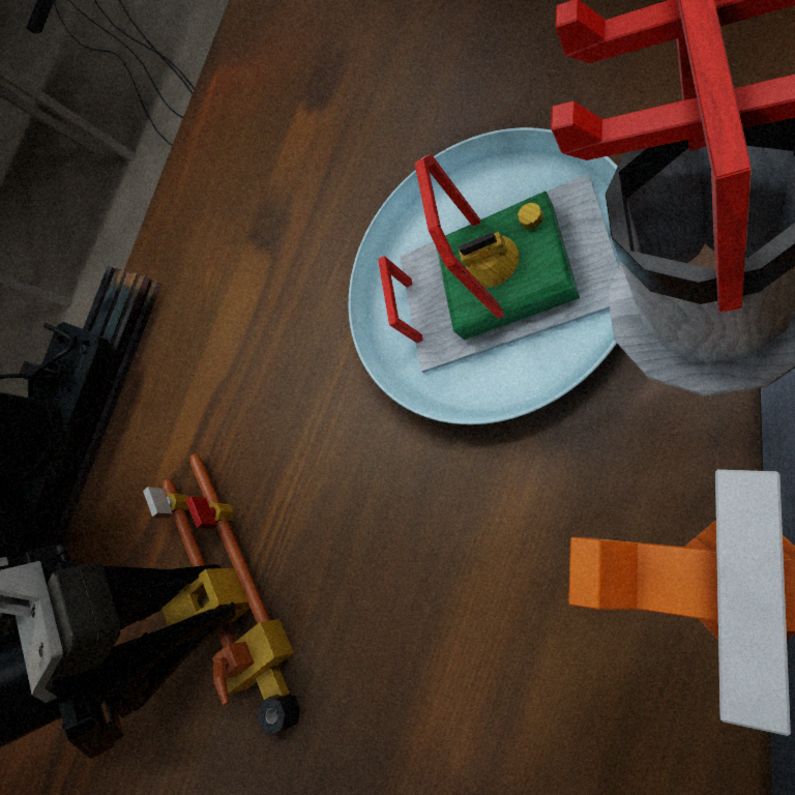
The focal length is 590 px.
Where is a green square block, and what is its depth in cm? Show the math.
Location: (517, 268)
Edge pixels: (380, 278), (599, 206)
Size in the image = √((599 − 380)² + (278 − 206)²) = 231 px
Real size ≈ 13.3 cm
Depth = focal length × real size / size in the image = 590 × 13.3 / 231 = 34.0 cm
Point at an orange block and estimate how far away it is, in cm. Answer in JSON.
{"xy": [229, 654], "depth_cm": 35.6}
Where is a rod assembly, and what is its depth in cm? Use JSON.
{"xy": [239, 586], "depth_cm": 39.4}
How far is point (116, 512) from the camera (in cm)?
49.1
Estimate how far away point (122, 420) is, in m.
0.513
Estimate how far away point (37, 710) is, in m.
0.316
